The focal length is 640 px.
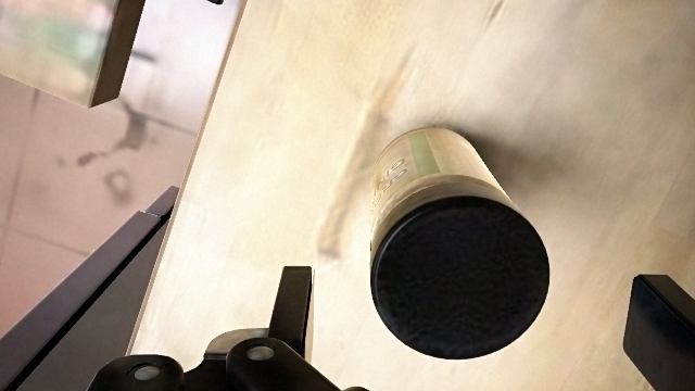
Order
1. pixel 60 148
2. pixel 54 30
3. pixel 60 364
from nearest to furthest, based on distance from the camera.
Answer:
1. pixel 54 30
2. pixel 60 364
3. pixel 60 148

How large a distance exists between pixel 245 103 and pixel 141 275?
24.38 inches

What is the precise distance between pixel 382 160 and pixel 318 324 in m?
0.09

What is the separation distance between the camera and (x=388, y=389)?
0.30 meters

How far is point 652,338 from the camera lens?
0.15 metres

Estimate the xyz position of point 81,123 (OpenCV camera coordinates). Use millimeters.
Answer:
(-490, -133, 1183)

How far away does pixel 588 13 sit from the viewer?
0.25 m

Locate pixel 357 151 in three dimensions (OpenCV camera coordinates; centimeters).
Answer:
(0.4, -1.9, 27.0)

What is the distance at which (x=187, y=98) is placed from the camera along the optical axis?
45.94 inches

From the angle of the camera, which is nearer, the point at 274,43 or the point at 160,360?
the point at 160,360

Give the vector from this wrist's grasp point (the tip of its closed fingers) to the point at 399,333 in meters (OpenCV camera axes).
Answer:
(-0.016, 0.014, 0.010)

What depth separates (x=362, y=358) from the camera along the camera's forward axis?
29.8 centimetres

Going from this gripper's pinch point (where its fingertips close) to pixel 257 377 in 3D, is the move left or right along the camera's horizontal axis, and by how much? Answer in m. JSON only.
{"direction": "left", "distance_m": 0.045}

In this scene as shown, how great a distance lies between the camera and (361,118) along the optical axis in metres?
0.27

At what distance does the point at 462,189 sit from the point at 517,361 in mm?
155

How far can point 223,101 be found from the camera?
26.5 centimetres

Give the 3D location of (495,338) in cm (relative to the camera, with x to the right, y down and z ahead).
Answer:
(4.1, 4.0, 17.7)

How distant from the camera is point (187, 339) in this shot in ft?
0.97

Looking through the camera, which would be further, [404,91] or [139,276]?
[139,276]

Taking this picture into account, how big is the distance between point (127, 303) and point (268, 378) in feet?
2.30

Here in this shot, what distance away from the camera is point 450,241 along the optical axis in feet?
0.56

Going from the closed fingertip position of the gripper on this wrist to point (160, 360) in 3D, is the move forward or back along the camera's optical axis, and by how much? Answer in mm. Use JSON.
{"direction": "back", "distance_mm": 60}

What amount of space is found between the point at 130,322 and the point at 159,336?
1.506 feet

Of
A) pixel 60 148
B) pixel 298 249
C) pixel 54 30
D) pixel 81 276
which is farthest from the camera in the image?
pixel 60 148

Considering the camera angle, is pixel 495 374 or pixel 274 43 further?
pixel 495 374

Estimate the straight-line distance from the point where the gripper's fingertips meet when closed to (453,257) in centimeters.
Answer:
0.9

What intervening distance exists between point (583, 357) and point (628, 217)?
0.227 ft
